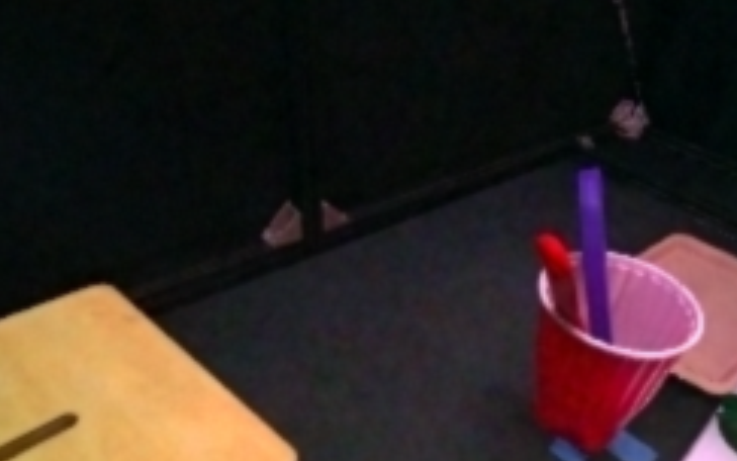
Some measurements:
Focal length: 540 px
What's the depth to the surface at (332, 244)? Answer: 520 millimetres
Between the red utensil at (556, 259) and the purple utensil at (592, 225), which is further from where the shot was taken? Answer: the purple utensil
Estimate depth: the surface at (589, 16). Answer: 663 millimetres
